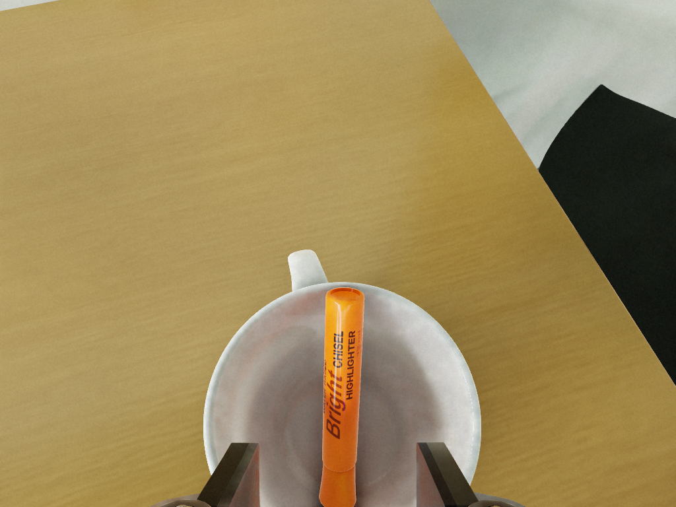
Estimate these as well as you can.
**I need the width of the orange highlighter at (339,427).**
1.8 cm

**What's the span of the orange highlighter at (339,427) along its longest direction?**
9.4 cm

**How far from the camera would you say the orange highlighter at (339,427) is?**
23.1 cm

